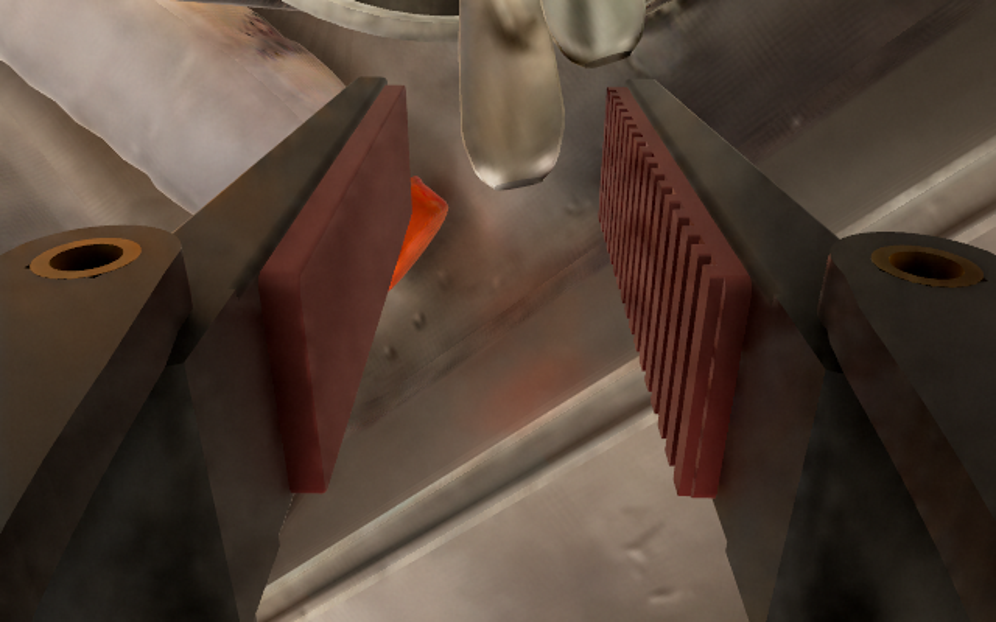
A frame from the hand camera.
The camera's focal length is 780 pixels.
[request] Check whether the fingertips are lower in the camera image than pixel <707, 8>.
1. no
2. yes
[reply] 2. yes
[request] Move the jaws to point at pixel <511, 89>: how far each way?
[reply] right by 1 millimeter, up by 9 millimeters
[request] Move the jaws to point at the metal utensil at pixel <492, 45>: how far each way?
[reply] left by 2 millimeters, up by 15 millimeters
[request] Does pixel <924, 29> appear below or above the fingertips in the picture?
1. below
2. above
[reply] 2. above
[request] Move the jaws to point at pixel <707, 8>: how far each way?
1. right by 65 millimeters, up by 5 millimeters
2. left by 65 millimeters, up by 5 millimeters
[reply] 1. right by 65 millimeters, up by 5 millimeters
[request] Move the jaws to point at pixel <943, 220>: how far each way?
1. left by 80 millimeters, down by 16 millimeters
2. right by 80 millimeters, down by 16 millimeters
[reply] 2. right by 80 millimeters, down by 16 millimeters
